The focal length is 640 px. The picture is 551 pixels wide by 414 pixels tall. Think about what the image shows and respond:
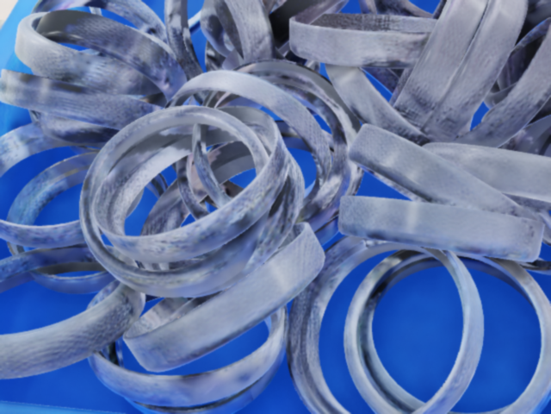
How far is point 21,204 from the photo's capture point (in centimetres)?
23.8

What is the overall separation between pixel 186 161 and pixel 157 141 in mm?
13

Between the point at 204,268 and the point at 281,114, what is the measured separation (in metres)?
0.051

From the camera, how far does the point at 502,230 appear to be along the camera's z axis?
0.165 meters

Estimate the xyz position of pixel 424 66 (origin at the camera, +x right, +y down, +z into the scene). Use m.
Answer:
(0.046, -0.043, 0.197)

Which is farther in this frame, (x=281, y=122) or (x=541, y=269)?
(x=281, y=122)

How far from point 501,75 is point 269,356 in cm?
12.9

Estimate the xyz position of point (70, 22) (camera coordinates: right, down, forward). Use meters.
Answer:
(-0.071, -0.063, 0.221)

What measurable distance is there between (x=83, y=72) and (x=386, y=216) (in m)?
0.118

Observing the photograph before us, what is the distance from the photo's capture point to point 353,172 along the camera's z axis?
0.223 metres

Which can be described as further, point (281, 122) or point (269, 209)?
point (281, 122)

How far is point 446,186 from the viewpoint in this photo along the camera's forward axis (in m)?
0.164

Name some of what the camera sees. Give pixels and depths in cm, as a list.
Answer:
- grey ring (162, 332): 15.2 cm

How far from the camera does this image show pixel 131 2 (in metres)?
0.276

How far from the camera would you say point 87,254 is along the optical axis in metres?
0.214

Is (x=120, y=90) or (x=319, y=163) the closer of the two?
(x=319, y=163)

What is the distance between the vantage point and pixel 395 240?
0.556 feet

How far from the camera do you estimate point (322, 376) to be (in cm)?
19.3
